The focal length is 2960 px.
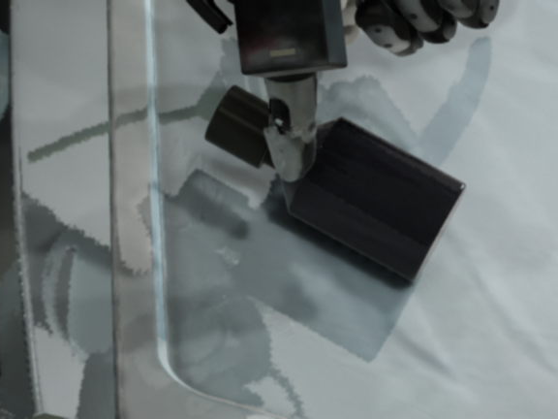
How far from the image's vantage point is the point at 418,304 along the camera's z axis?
1.109m

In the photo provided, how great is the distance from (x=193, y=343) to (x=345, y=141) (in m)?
0.115

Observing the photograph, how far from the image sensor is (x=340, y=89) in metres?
1.217

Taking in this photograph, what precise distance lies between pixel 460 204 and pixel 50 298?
22.4 cm

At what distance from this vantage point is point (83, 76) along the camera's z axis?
1.143 metres

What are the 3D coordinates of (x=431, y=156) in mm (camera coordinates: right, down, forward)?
(62, -21, 1202)

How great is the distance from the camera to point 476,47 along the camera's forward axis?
129.5 centimetres

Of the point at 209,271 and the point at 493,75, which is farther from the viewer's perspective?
the point at 493,75

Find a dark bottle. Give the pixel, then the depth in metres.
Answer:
[367,214], 1.097 metres

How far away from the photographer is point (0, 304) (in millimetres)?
1038

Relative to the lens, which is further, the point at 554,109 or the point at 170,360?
the point at 554,109

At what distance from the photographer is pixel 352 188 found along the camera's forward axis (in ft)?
3.599

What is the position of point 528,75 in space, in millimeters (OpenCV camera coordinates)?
(109, -59, 1293)

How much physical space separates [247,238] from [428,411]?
0.100 metres

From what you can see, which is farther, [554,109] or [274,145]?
[554,109]

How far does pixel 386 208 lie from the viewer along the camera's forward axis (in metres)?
1.096

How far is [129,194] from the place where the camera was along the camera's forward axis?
108.7 centimetres

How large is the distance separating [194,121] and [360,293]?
0.344 ft
